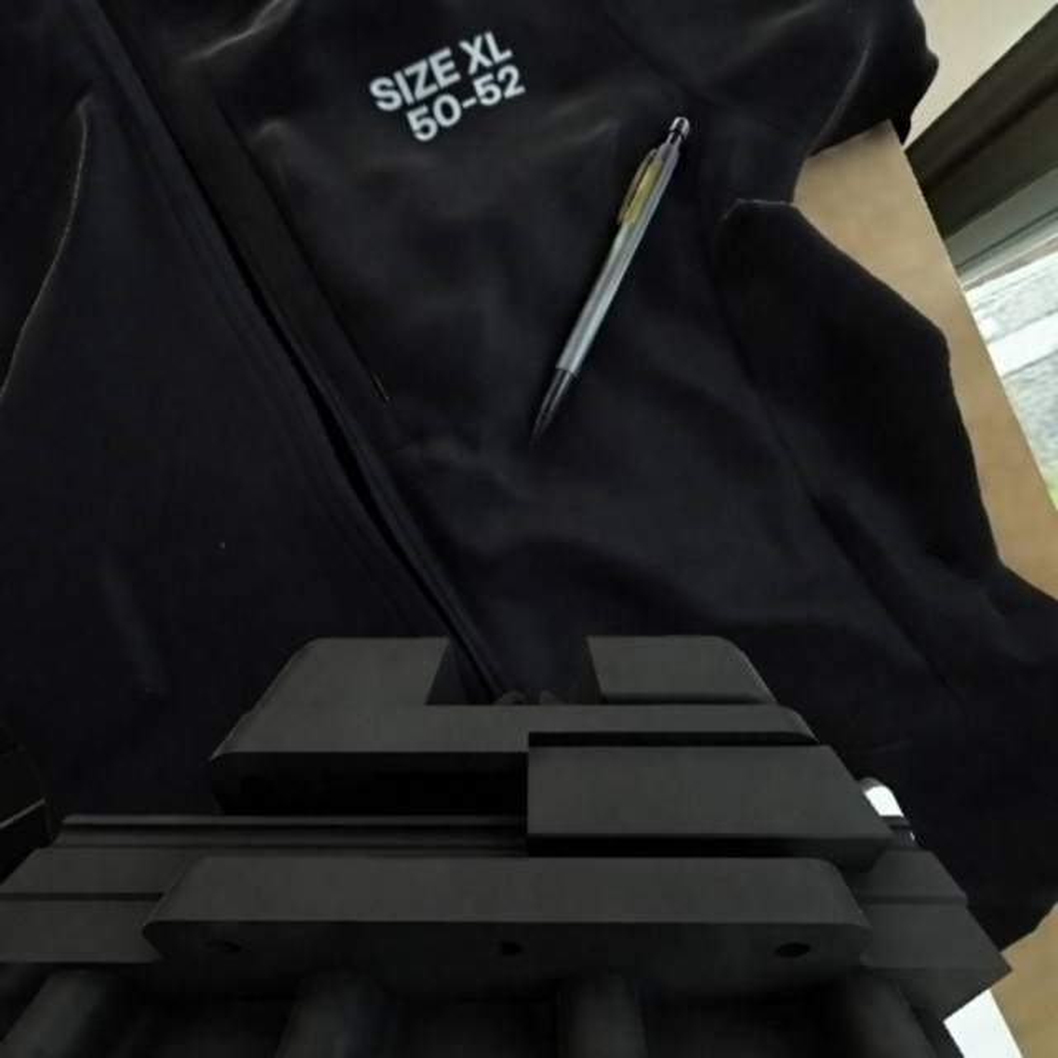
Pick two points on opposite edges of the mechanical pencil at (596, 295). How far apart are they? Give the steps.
Real size ≈ 13.8 cm
Endpoints: (534, 428), (680, 117)
Apparent size = √((680 − 534)² + (428 − 117)²) = 344 px
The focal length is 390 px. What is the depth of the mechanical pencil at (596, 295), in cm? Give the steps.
Distance from the camera = focal length × real size ÷ apparent size = 390 × 13.8 ÷ 344 = 15.6 cm
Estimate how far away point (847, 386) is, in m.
0.16
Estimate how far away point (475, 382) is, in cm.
15.6
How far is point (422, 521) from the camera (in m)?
0.17
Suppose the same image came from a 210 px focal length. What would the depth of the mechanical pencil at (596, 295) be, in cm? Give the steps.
Distance from the camera = focal length × real size ÷ apparent size = 210 × 13.8 ÷ 344 = 8.4 cm
